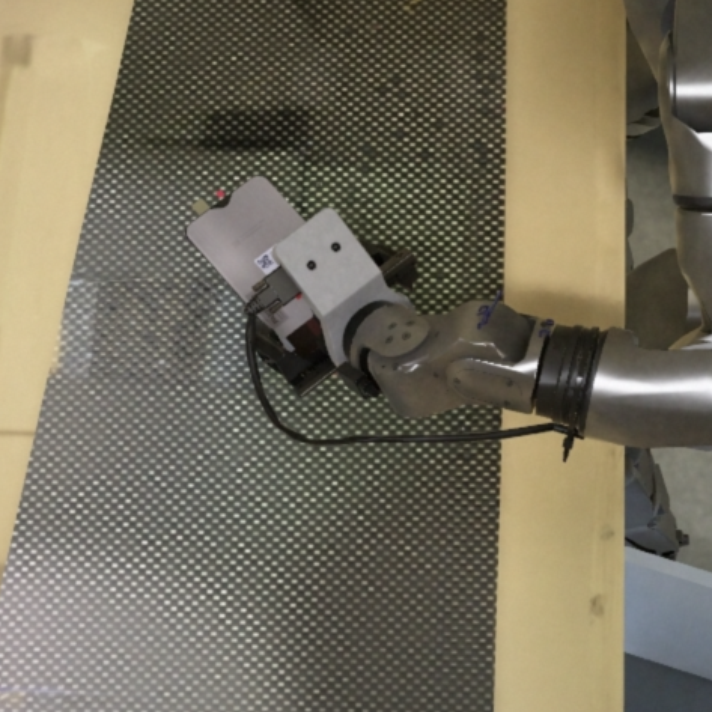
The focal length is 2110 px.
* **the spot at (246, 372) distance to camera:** 1.46 m
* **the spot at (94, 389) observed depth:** 1.45 m
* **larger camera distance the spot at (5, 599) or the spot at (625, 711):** the spot at (625, 711)
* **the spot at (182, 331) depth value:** 1.47 m
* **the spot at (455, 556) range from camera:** 1.40 m
